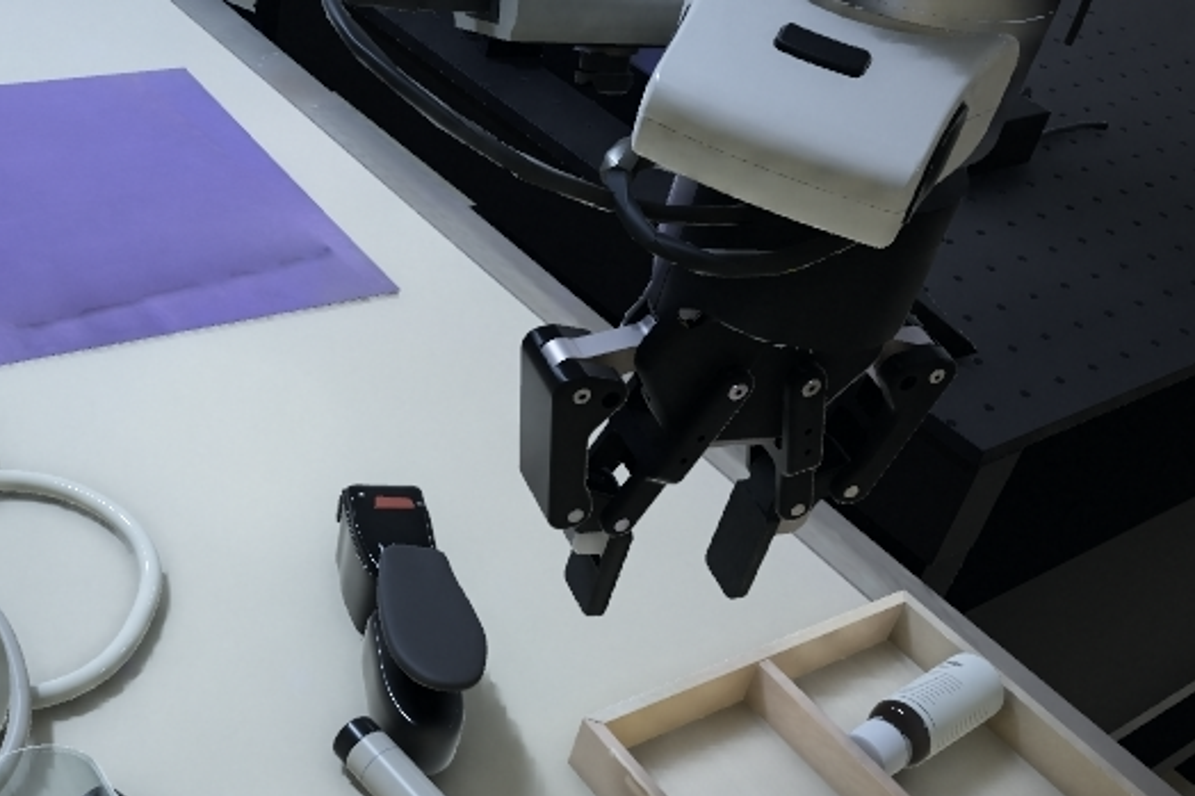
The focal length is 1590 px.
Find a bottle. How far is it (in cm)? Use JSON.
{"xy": [952, 696], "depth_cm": 61.2}
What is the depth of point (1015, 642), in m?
1.15
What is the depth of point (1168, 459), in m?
1.23
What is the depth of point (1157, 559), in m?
1.24
